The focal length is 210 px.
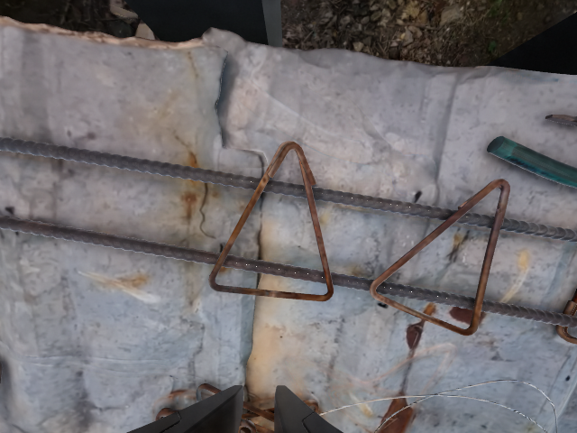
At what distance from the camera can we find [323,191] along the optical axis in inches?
6.95

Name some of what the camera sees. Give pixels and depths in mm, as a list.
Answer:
- grey rebar [198,172]: 172 mm
- loose stirrup [282,154]: 164 mm
- brown rebar [206,258]: 183 mm
- green handled end cutting pliers [541,167]: 180 mm

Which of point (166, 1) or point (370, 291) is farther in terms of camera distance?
point (166, 1)

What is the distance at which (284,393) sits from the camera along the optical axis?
79 mm

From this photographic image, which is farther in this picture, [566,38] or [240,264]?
[566,38]

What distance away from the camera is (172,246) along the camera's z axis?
184mm

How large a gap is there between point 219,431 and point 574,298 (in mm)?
337

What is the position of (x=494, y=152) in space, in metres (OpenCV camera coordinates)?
(0.179, -0.056, 0.184)

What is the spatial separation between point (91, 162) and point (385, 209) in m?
0.247

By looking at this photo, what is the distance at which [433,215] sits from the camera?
0.181 metres

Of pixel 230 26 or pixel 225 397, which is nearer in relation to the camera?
pixel 225 397

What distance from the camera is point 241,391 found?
0.286ft

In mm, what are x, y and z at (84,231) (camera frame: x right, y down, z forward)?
(-175, 13, 181)

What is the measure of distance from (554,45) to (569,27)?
24 millimetres

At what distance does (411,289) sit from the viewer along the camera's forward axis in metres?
0.192

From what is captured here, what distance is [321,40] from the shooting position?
3.372ft

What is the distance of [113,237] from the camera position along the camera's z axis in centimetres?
18.1

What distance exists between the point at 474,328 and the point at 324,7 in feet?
4.487
